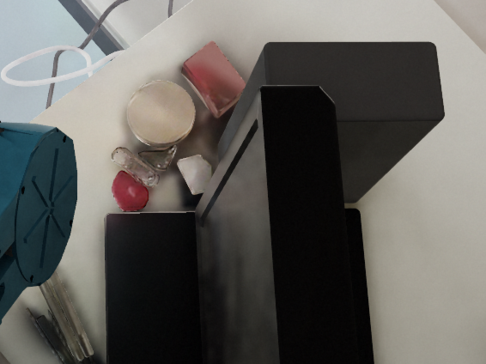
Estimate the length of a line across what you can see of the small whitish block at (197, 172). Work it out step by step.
Real size ≈ 2.0 cm
Edge pixels: (184, 179), (211, 165)
Apparent size = √((211 - 184)² + (179 - 165)²) = 30 px
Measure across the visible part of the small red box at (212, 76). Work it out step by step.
Real size ≈ 4.3 cm
Edge pixels: (195, 54), (233, 104)
Apparent size = √((233 - 195)² + (104 - 54)²) = 63 px
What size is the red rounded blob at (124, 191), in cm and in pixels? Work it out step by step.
Real size ≈ 2.7 cm
Edge pixels: (112, 182), (145, 207)
Apparent size = √((145 - 112)² + (207 - 182)²) = 41 px
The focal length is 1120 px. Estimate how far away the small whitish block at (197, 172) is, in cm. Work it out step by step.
Distance = focal length × real size / apparent size = 1120 × 2.0 / 30 = 74.7 cm
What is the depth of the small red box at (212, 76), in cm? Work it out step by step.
Distance = focal length × real size / apparent size = 1120 × 4.3 / 63 = 76.4 cm
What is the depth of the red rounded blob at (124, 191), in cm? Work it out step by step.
Distance = focal length × real size / apparent size = 1120 × 2.7 / 41 = 73.8 cm
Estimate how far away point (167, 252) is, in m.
0.724
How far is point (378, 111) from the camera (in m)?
0.584
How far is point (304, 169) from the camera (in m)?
0.496
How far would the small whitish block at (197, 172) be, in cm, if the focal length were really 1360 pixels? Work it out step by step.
Distance = focal length × real size / apparent size = 1360 × 2.0 / 30 = 90.7 cm
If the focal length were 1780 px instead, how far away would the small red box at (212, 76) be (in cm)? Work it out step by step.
Distance = focal length × real size / apparent size = 1780 × 4.3 / 63 = 121.5 cm
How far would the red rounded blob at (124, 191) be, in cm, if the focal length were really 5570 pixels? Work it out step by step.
Distance = focal length × real size / apparent size = 5570 × 2.7 / 41 = 366.8 cm
